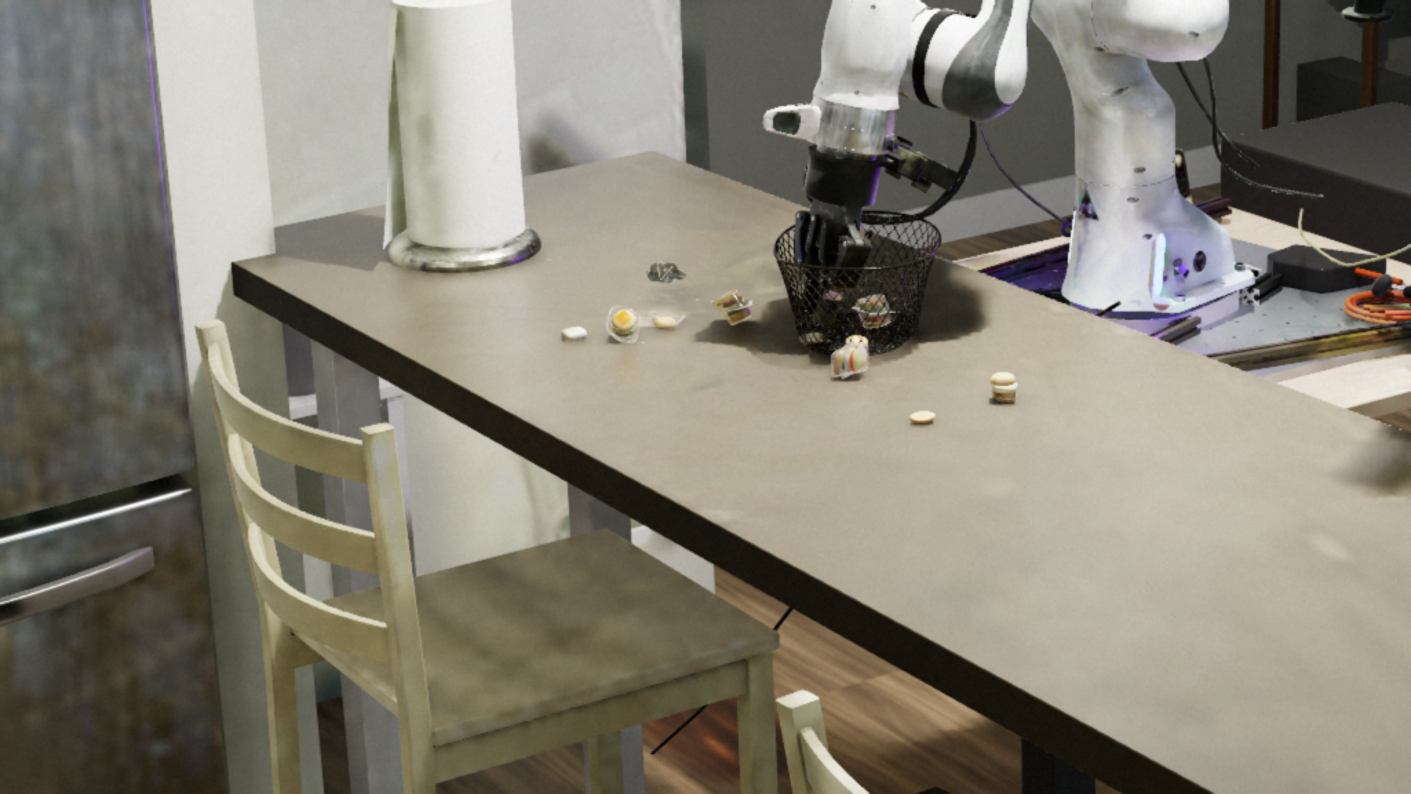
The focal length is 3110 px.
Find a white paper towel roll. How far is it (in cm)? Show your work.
Position in the image: (427, 182)
Edge pixels: (388, 124), (517, 124)
Apparent size = 517 - 388 = 129 px
Physical size ≈ 14.8 cm
Depth = focal length · physical size / apparent size = 3110 · 14.8 / 129 = 356.8 cm
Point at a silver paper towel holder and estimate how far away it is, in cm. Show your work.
Position in the image: (430, 257)
Edge pixels: (388, 252), (541, 247)
Apparent size = √((541 - 388)² + (252 - 247)²) = 153 px
Physical size ≈ 17.6 cm
Depth = focal length · physical size / apparent size = 3110 · 17.6 / 153 = 357.8 cm
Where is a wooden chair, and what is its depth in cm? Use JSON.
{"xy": [498, 637], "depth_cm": 329.1}
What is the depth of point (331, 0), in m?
4.360
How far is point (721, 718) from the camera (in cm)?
453.1
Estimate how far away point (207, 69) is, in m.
3.544
